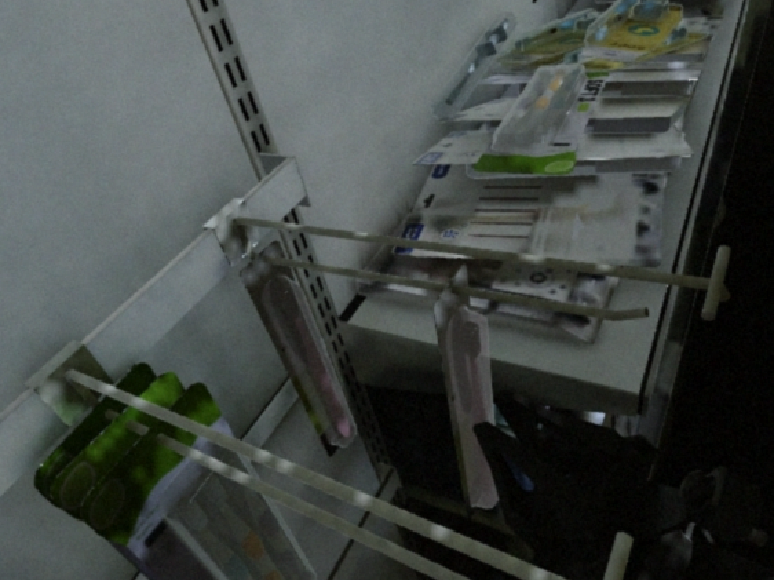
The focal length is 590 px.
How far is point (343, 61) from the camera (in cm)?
51.2
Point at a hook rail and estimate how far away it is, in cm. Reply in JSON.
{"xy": [18, 423], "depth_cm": 29.2}
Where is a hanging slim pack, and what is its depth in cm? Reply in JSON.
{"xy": [325, 405], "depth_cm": 48.5}
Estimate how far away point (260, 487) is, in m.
0.255
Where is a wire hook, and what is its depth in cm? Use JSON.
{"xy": [233, 232], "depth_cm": 38.9}
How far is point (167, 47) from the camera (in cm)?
36.1
